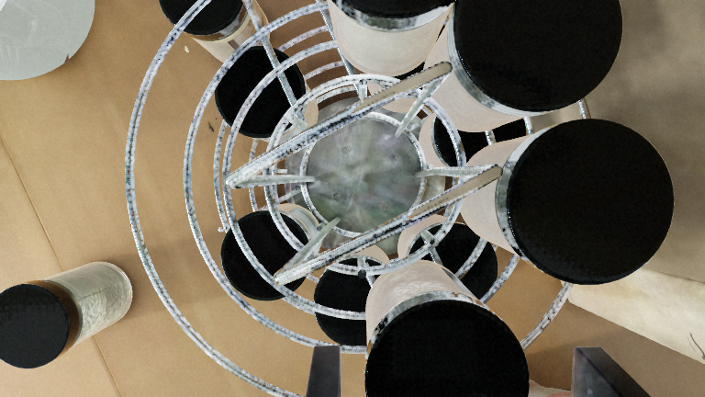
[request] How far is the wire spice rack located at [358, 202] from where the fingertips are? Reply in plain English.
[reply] From the fingertips, the distance to the wire spice rack located at [358, 202] comes to 22.3 cm.
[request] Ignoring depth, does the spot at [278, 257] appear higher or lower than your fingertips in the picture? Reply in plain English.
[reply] The spot at [278, 257] is higher in the picture.
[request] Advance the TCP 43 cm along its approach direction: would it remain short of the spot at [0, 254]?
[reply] no
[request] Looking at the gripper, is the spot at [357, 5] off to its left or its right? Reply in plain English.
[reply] To bring the tool in line with the spot at [357, 5], nudge it left.
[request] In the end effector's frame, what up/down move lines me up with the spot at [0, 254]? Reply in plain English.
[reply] The up/down offset of the spot at [0, 254] from the tool axis, in the gripper's own frame, is 2.8 cm down.
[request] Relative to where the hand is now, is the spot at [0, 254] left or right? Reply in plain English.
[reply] The lateral correction needed for the spot at [0, 254] is to the left.
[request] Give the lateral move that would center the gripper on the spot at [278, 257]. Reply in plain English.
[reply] The side-to-side move that centers the gripper on the spot at [278, 257] is 6.3 cm left.
